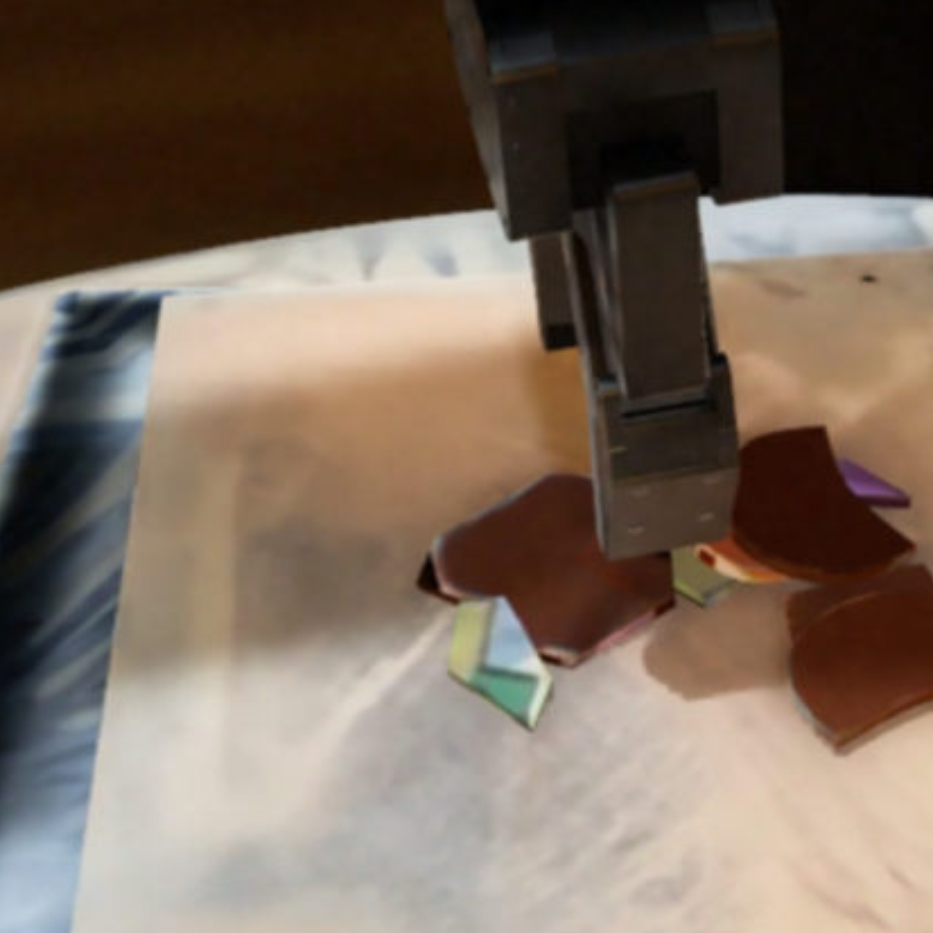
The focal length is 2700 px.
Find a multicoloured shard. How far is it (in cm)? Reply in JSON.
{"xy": [504, 665], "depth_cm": 60.1}
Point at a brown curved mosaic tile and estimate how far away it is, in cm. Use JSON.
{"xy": [771, 513], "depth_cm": 62.2}
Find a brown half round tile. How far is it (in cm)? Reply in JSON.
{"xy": [879, 651], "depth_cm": 59.2}
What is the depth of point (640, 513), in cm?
54.8
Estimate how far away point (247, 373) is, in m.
0.693
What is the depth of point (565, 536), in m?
0.629
